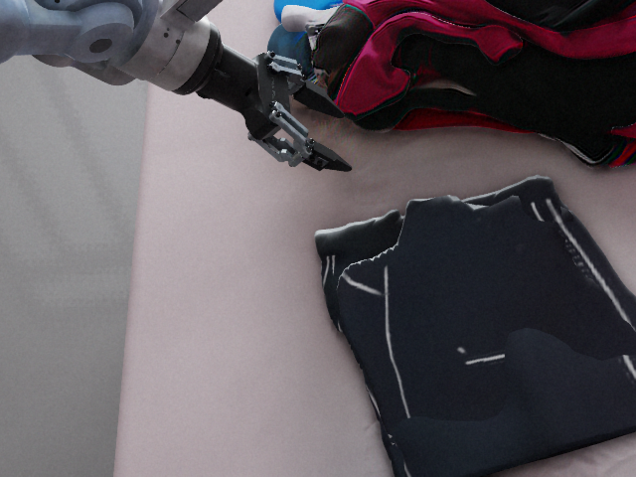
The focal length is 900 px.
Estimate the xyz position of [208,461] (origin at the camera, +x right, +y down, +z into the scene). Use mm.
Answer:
(-103, 210, 851)

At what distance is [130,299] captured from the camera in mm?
994

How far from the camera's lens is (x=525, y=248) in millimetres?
945

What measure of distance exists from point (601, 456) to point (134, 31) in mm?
553

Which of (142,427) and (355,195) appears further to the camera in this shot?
(355,195)

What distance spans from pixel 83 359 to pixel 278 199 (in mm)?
691

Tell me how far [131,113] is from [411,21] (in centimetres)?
108.7

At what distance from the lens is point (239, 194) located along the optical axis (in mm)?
1062

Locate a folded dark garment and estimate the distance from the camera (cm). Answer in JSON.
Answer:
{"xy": [471, 306], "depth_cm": 90.8}

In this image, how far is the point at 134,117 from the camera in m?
1.969

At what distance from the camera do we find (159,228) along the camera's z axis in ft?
3.438

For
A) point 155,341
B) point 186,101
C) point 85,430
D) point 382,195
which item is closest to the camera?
point 155,341

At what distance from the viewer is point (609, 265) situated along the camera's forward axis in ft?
3.022

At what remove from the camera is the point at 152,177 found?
3.618 ft

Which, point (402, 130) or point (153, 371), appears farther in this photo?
point (402, 130)

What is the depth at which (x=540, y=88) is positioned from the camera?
1.025 m

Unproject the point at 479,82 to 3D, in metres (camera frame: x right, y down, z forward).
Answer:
(0.188, -0.181, 1.049)

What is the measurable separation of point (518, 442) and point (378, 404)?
0.439 ft
